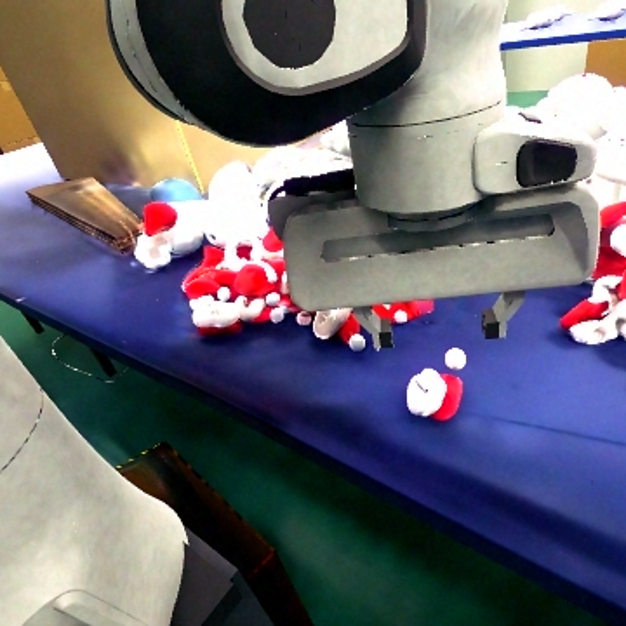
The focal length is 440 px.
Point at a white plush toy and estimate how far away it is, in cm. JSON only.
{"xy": [199, 218], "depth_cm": 71.5}
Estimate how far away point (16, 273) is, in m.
0.745
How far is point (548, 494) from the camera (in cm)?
28.7
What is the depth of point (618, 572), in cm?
24.5
